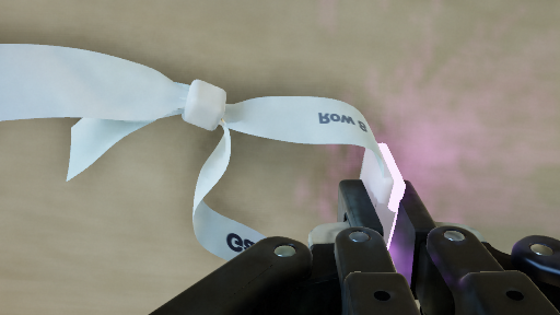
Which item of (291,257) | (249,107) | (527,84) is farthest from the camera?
(527,84)

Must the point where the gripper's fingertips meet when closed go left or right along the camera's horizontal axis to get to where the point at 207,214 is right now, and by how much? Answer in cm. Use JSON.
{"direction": "left", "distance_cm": 5.5}

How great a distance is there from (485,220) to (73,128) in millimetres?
156

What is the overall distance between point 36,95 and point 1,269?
4.02 inches

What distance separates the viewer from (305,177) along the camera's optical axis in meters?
0.183

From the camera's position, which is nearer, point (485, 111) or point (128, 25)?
point (128, 25)

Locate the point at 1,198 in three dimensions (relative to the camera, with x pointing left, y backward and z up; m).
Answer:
(0.097, -0.177, -0.014)

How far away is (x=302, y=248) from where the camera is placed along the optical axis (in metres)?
0.117

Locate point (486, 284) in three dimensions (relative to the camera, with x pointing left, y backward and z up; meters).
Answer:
(-0.039, -0.095, -0.024)

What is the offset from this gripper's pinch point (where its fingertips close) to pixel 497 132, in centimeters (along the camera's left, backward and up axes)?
(-4.6, -1.1, 2.4)

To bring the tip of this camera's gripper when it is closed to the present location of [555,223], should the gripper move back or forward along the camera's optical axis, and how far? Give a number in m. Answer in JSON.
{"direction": "forward", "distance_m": 0.039}

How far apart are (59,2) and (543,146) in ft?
0.547

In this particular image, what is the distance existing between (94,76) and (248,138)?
2.24 inches

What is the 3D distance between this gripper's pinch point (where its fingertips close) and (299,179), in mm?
29

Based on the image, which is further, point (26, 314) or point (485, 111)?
point (26, 314)

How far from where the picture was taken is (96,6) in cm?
14.2

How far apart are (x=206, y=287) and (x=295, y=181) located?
85 mm

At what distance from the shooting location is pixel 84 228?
0.614 ft

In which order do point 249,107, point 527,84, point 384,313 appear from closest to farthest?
point 384,313, point 249,107, point 527,84

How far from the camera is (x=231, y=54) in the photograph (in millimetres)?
154

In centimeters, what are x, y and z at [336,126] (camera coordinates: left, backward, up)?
(-1.6, -14.1, 0.9)

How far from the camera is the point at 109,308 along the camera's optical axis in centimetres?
21.3

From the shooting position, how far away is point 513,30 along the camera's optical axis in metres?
0.157

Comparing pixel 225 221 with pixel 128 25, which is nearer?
pixel 128 25

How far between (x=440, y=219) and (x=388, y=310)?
0.120 m

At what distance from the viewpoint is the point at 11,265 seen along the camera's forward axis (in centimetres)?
19.4

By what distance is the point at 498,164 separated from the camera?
18.7 cm
